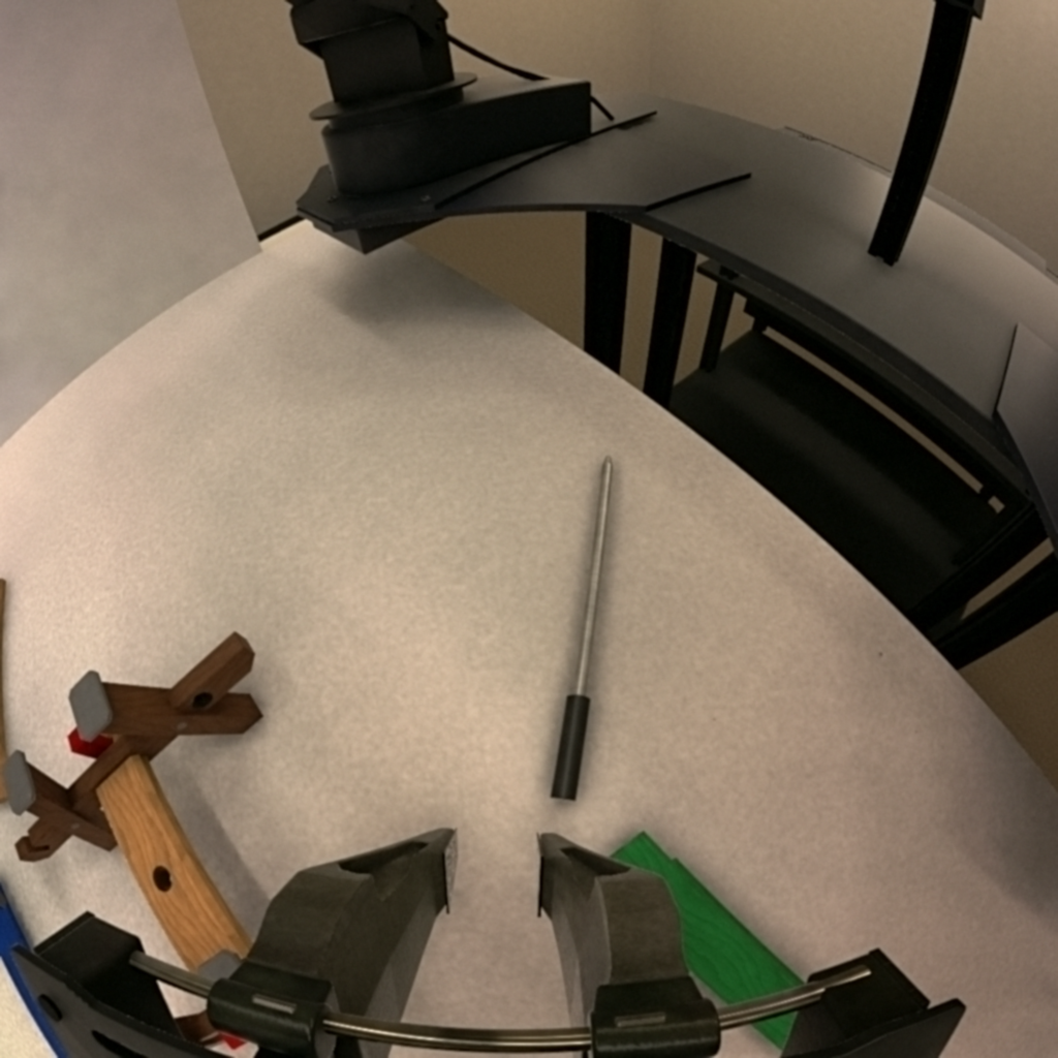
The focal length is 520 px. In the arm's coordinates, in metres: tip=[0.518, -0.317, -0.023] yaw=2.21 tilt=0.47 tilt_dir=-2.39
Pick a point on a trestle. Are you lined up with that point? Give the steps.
Trestle: pixel (75, 809)
Spot straight below the gripper: (514, 834)
Gap right in the picture ≈ -0.205 m
Gap up in the picture ≈ -0.024 m (as if seen from straight overhead; perspective puts the point's pixel above the landing spot)
Picture right, in the arm's axes = (cos(yaw), sin(yaw)) = (cos(2.21), sin(2.21)) = (-0.597, 0.803)
Picture up, in the arm's axes = (-sin(yaw), cos(yaw)) = (-0.803, -0.597)
Move = gap right × picture right + gap up × picture up = -0.205 × (-0.597, 0.803) + (-0.024) × (-0.803, -0.597) = (0.142, -0.150) m
Target = tip + move = (0.518, -0.317) + (0.142, -0.150) = (0.660, -0.467) m
Length of the move = √(0.142² + (-0.150)²) = 0.207 m
Lined up (within 0.02 m)? 0.207 ≥ 0.02, so no
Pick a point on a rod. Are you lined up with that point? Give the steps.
Rod: pixel (571, 771)
Spot straight below the gripper: (514, 834)
Gap right in the picture ≈ 0.024 m
Gap up in the picture ≈ 0.027 m
Picture right, in the arm's axes = (cos(yaw), sin(yaw)) = (cos(2.21), sin(2.21)) = (-0.597, 0.803)
Picture up, in the arm's axes = (-sin(yaw), cos(yaw)) = (-0.803, -0.597)
Move = gap right × picture right + gap up × picture up = 0.024 × (-0.597, 0.803) + 0.027 × (-0.803, -0.597) = (-0.036, 0.003) m
Target = tip + move = (0.518, -0.317) + (-0.036, 0.003) = (0.482, -0.314) m
Length of the move = √((-0.036)² + 0.003²) = 0.036 m
Lined up (within 0.02 m)? 0.036 ≥ 0.02, so no
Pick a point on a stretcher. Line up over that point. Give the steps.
Stretcher: pixel (132, 795)
Spot straight below the gripper: (514, 834)
Gap right in the picture ≈ -0.163 m
Gap up in the picture ≈ -0.007 m (as if seen from straight overhead; perspective puts the point's pixel above the landing spot)
Picture right, in the arm's axes = (cos(yaw), sin(yaw)) = (cos(2.21), sin(2.21)) = (-0.597, 0.803)
Picture up, in the arm's axes = (-sin(yaw), cos(yaw)) = (-0.803, -0.597)
Move = gap right × picture right + gap up × picture up = -0.163 × (-0.597, 0.803) + (-0.007) × (-0.803, -0.597) = (0.103, -0.127) m
Target = tip + move = (0.518, -0.317) + (0.103, -0.127) = (0.621, -0.444) m
Length of the move = √(0.103² + (-0.127)²) = 0.164 m
Lined up already (within 0.02 m)? 0.164 ≥ 0.02, so no
